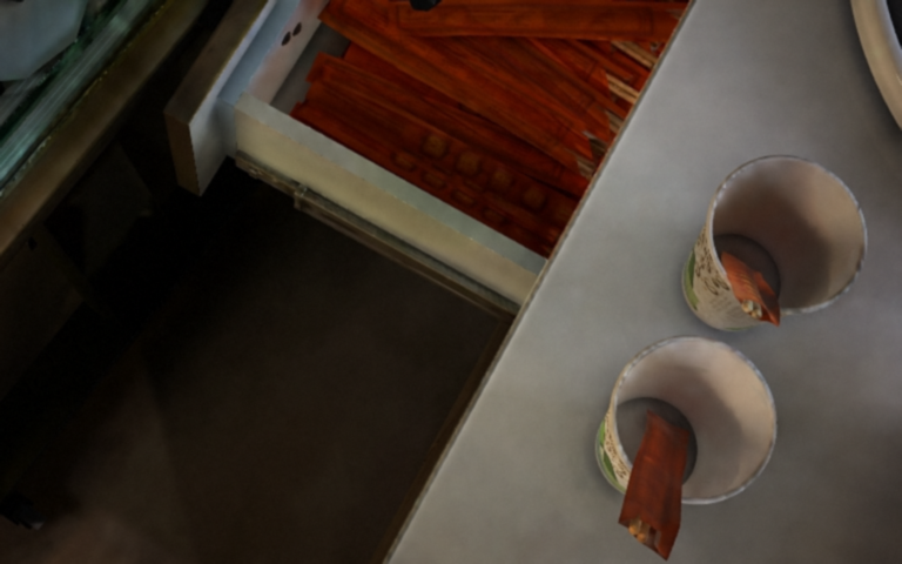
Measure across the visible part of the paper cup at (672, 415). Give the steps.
Real size ≈ 9.0 cm
Edge pixels: (609, 406), (776, 432)
Size in the image = √((776 - 609)² + (432 - 406)²) = 169 px
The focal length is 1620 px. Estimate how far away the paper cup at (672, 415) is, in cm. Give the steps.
Depth = focal length · real size / size in the image = 1620 · 9.0 / 169 = 86.3 cm
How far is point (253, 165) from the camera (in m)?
1.132
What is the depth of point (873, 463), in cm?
97.7
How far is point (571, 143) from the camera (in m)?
1.148
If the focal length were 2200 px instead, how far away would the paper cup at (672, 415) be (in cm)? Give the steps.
Depth = focal length · real size / size in the image = 2200 · 9.0 / 169 = 117.2 cm
